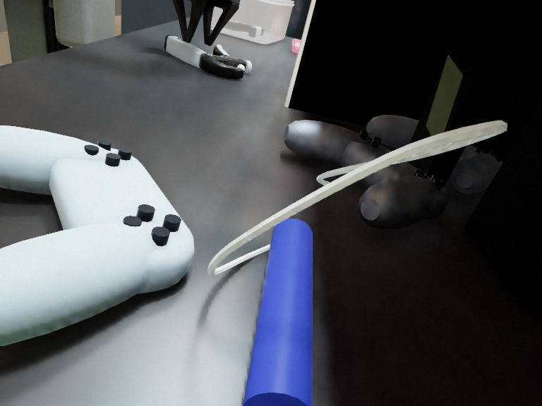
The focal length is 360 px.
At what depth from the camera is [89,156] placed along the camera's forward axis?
0.22 m

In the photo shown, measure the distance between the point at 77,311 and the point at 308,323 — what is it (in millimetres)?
92

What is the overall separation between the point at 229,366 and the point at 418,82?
473mm

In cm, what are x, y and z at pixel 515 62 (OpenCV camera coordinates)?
(33.3, -19.2, 49.5)

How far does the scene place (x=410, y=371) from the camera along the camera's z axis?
0.17 m

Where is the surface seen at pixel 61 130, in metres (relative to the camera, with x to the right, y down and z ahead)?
(-0.175, -0.060, 0.304)

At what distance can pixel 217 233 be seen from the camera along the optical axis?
0.23m

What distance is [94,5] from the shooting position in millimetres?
892

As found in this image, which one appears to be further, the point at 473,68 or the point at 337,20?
the point at 337,20

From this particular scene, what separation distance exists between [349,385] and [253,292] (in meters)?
0.06

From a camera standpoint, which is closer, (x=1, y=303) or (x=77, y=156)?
(x=1, y=303)

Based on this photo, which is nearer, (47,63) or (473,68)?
(473,68)

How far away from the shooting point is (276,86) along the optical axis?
1.976ft

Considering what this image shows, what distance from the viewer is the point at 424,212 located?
270 millimetres

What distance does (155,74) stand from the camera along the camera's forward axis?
50.7 centimetres

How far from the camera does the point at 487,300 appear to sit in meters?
0.23

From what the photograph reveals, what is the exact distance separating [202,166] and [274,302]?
17.2cm
